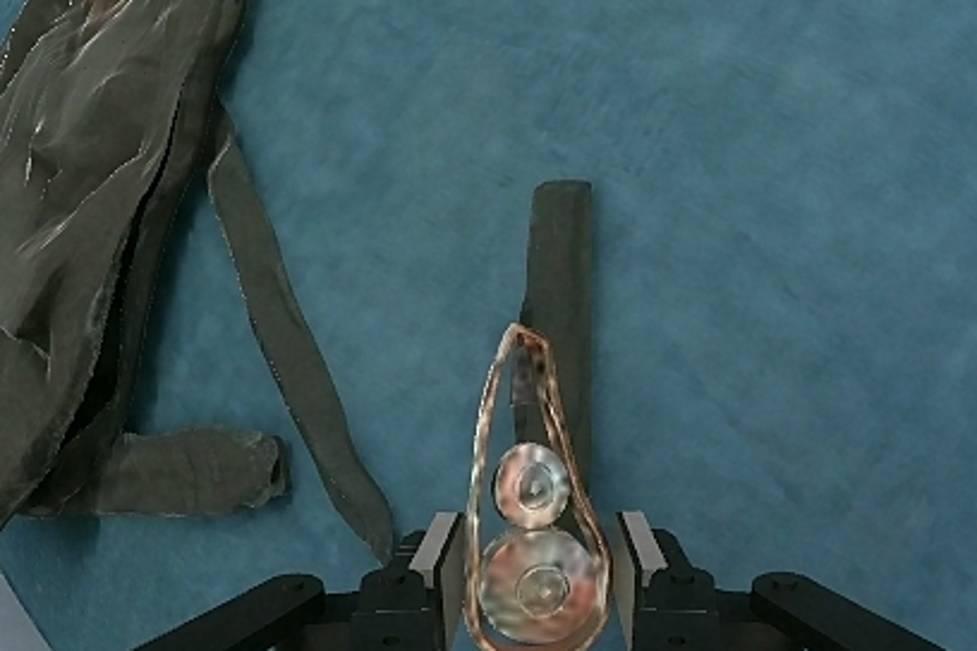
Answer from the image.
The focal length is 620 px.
forward gripper travel left to the dark grey backpack located at 61,125: 13.4 cm
offset from gripper axis to the dark grey backpack located at 61,125: left by 28.3 cm, up by 16.9 cm
